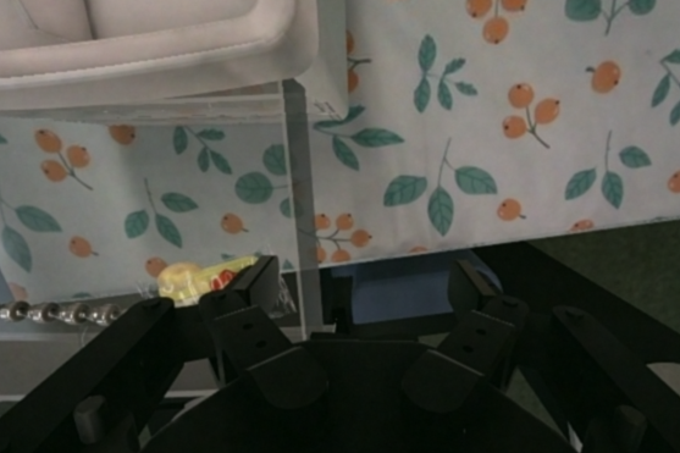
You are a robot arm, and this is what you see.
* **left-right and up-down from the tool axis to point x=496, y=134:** Right: 11.9 cm, then up: 6.8 cm.
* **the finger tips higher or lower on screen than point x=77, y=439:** Higher.
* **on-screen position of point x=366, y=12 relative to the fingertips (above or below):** Above.
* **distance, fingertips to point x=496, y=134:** 20.0 cm.
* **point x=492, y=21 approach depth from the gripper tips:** 14.7 cm.
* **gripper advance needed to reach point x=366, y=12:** 14.7 cm.
